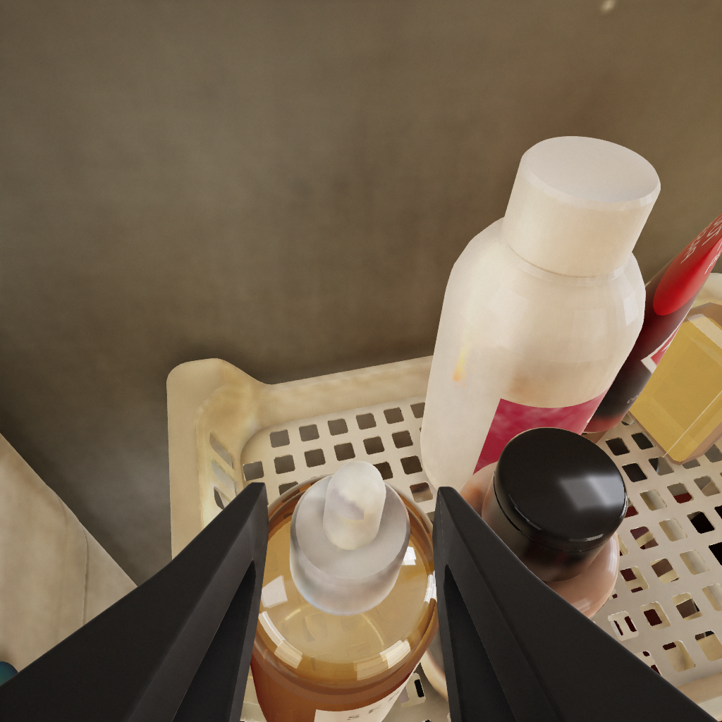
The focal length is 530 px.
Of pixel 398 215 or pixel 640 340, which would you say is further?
pixel 398 215

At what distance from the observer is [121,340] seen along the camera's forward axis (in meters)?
0.226

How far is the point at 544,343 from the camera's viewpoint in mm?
138

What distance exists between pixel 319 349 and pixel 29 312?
0.123 m

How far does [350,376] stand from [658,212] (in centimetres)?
16.5

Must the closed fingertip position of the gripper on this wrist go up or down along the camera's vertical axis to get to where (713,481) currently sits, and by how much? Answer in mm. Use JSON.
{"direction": "down", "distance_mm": 24}

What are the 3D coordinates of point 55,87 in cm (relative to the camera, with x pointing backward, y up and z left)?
(-15.1, 7.8, 8.7)

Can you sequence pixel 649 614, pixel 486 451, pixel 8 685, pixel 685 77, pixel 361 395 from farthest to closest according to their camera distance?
pixel 649 614
pixel 361 395
pixel 685 77
pixel 486 451
pixel 8 685

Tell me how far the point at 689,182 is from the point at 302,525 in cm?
23.9

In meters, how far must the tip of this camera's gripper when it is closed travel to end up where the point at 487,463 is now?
0.086

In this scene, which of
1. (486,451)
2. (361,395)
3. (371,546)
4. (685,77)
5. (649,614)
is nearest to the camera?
(371,546)

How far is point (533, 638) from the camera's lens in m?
0.059

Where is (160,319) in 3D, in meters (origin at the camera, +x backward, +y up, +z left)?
(-0.223, 0.018, 0.085)

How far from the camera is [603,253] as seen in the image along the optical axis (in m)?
0.127

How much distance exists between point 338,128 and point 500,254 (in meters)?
0.078

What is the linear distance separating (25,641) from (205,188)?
0.557ft

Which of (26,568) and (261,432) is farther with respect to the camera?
(261,432)

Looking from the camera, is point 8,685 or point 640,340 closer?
point 8,685

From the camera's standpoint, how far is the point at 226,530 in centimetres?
8.3

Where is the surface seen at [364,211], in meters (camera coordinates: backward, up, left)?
(-0.208, 0.059, -0.001)

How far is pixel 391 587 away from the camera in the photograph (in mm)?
110

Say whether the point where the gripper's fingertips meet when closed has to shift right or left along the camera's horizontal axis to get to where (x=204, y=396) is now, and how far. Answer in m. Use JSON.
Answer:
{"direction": "left", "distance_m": 0.060}

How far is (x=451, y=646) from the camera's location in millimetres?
91

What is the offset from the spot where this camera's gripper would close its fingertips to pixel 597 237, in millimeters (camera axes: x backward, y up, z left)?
(-14, 59, -57)

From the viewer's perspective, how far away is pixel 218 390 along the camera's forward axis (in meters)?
0.212

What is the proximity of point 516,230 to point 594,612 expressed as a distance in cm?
9.1

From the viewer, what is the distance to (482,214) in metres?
0.224
